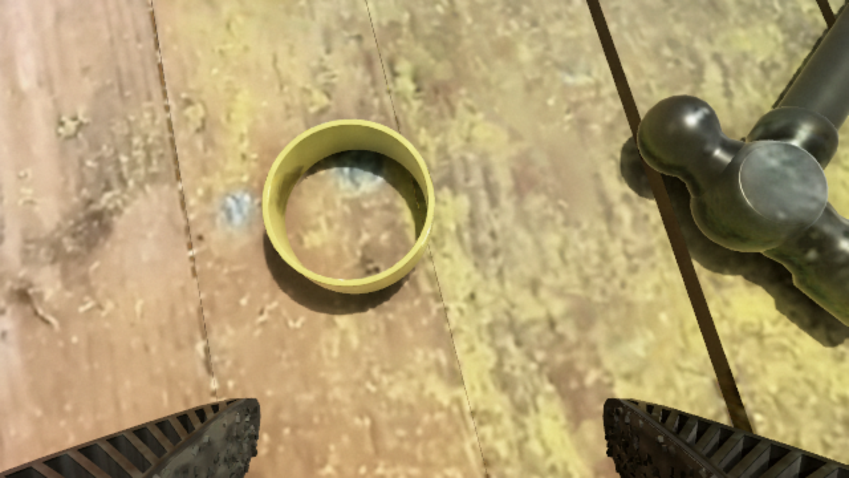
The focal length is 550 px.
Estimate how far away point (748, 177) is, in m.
0.158
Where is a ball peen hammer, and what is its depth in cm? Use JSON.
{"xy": [734, 199], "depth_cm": 15.9}
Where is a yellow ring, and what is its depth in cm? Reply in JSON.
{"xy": [297, 165], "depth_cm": 17.8}
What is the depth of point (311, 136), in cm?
16.8
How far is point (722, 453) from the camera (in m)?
0.078
